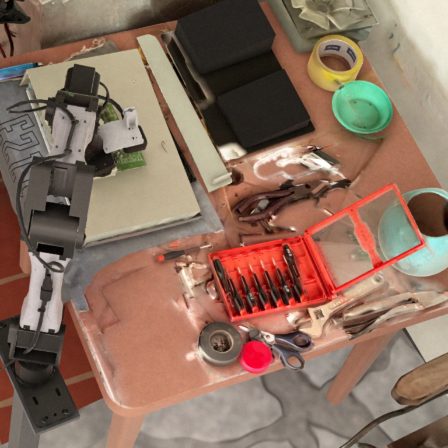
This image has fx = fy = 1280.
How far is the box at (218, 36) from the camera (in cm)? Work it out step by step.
Actual span ~ 17.6 cm
Edge pixels: (184, 51), (266, 17)
Span in pixels = sqrt((266 - 184)**2 + (51 - 17)**2) = 89 px
Depth = focal length * actual span / span in pixels = 1280 * 17.6 / 89 = 253.1 cm
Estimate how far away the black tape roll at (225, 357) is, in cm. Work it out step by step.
Actual span ~ 8.0 cm
Edge pixels: (209, 364), (229, 324)
Span in pixels = sqrt((229 - 209)**2 + (364 - 324)**2) = 45 px
Depth = focal length * actual span / span in pixels = 1280 * 8.0 / 45 = 227.6 cm
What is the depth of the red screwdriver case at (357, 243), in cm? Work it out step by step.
Actual span ~ 20.1 cm
Edge pixels: (315, 267), (411, 214)
Span in pixels = sqrt((411 - 315)**2 + (267 - 214)**2) = 110 px
Depth = focal length * actual span / span in pixels = 1280 * 20.1 / 110 = 233.9 cm
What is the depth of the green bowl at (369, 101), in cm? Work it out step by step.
Actual span ~ 12.2 cm
Edge pixels: (332, 107), (391, 107)
Span in pixels = 391 - 332 = 59 px
Depth = focal length * actual span / span in pixels = 1280 * 12.2 / 59 = 264.7 cm
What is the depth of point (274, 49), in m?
2.595
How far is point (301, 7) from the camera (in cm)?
257.7
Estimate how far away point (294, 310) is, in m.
2.303
